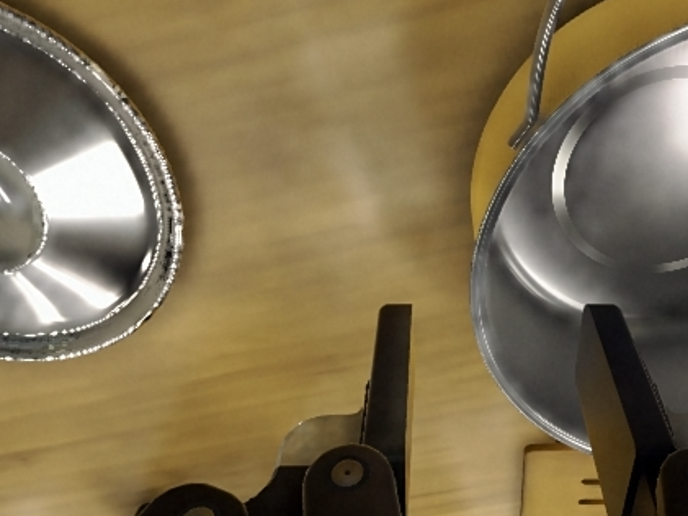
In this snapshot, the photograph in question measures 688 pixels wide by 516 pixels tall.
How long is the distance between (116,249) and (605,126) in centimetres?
14.7

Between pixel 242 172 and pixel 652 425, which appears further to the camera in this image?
pixel 242 172

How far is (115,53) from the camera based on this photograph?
7.04 inches

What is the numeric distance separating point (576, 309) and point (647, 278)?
2.5 cm

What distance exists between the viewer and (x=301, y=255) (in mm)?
206

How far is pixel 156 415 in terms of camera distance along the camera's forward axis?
0.25 meters

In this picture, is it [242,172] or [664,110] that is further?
[242,172]

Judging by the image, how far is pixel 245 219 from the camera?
201 millimetres

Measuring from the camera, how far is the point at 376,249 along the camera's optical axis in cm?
20.2

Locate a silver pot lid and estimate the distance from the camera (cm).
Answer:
[28, 247], 20.6 cm

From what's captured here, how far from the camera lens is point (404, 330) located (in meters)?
0.12

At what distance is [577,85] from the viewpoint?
12.2 centimetres

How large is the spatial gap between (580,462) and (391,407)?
6.55 inches

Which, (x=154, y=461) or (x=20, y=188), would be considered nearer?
(x=20, y=188)

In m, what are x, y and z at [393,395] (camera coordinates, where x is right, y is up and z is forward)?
(0.008, -0.022, 0.103)

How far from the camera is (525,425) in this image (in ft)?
0.77

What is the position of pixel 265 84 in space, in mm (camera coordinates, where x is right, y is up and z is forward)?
(-20, 47, 178)
